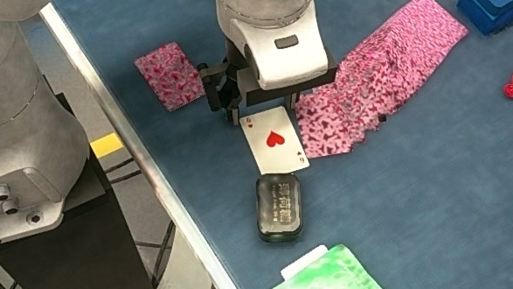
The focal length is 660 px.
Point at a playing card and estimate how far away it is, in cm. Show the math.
Pixel: (277, 134)
Edges: (252, 151), (296, 133)
Size in pixels = sqrt((296 - 252)^2 + (151 - 133)^2) = 48 px
Physical size: about 5.7 cm
Distance = focal length * physical size / size in pixels = 660 * 5.7 / 48 = 78.4 cm
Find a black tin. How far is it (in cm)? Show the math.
Pixel: (281, 224)
Edges: (278, 173), (280, 242)
Size in pixels = sqrt((280 - 278)^2 + (242 - 173)^2) = 69 px
Physical size: about 7.6 cm
Distance = focal length * physical size / size in pixels = 660 * 7.6 / 69 = 72.7 cm
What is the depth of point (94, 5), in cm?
83.4
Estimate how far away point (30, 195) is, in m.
0.659
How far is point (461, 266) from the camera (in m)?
0.738
